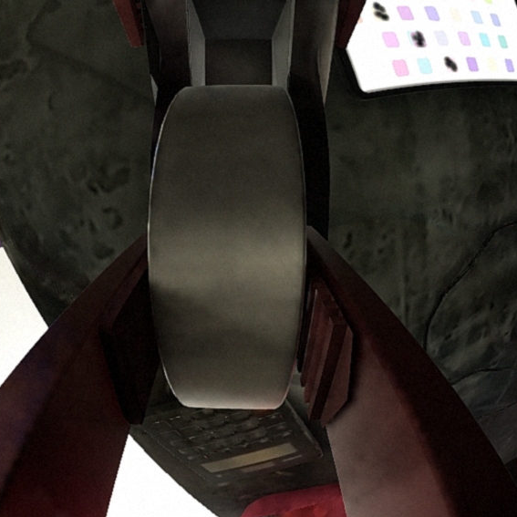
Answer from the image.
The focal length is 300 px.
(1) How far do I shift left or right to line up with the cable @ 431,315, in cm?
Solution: right by 14.9
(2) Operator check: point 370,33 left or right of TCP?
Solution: right
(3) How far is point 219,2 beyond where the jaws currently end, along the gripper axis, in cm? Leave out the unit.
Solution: 2.9
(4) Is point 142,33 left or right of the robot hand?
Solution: left
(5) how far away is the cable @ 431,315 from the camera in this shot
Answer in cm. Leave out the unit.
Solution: 19.0
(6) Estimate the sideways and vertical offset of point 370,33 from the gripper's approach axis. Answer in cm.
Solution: right by 7.0 and up by 9.9
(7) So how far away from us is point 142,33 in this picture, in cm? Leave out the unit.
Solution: 6.6
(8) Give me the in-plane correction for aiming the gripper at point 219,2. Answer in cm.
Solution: left by 0.4 and up by 8.3
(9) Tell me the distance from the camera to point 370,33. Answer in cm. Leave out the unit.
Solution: 10.0
